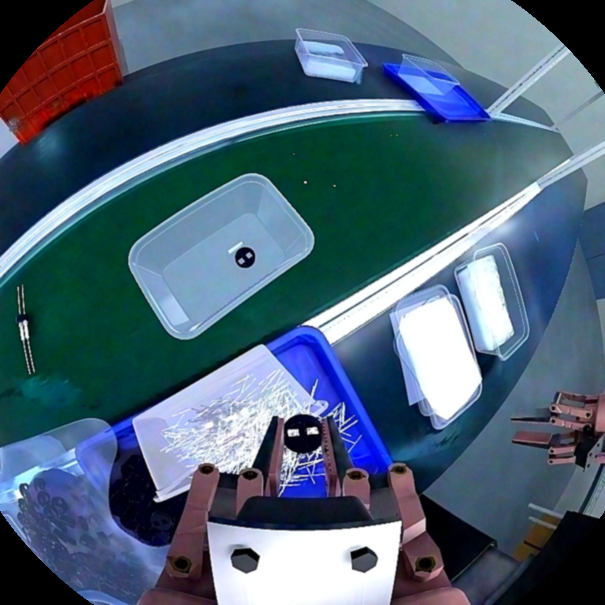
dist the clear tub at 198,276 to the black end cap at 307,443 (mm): 239
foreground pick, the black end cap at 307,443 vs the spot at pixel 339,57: black end cap at 307,443
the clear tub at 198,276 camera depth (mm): 300
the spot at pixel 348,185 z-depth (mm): 376
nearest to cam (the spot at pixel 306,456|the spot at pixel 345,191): spot at pixel 306,456
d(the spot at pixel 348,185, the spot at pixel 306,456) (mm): 402
